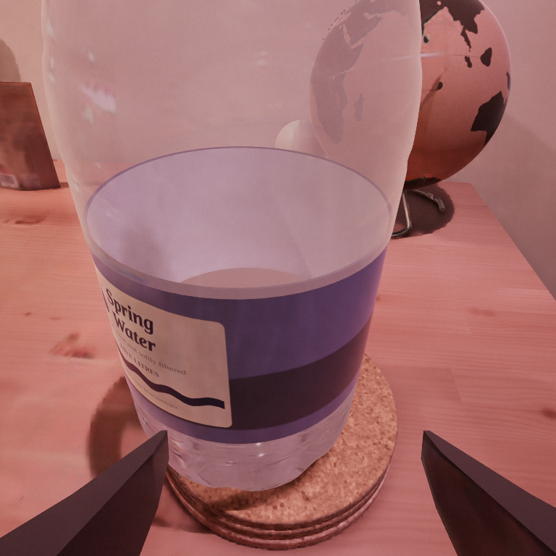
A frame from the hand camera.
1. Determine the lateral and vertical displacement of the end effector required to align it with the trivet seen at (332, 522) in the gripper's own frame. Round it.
3cm to the right / 13cm down
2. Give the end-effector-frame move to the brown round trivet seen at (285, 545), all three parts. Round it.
0cm to the left / 14cm down / 10cm forward
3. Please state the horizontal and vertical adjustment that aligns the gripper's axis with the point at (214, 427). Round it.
4cm to the left / 3cm down
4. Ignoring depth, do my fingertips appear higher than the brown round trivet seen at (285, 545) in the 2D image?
yes
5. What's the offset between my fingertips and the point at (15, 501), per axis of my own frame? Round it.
18cm to the left / 13cm down / 13cm forward
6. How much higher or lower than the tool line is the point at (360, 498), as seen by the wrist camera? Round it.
11cm down
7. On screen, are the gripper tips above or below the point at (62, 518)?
above
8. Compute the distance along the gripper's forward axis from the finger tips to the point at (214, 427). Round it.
6cm
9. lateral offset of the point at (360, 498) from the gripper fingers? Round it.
5cm to the right
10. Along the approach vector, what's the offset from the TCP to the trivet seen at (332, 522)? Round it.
10cm
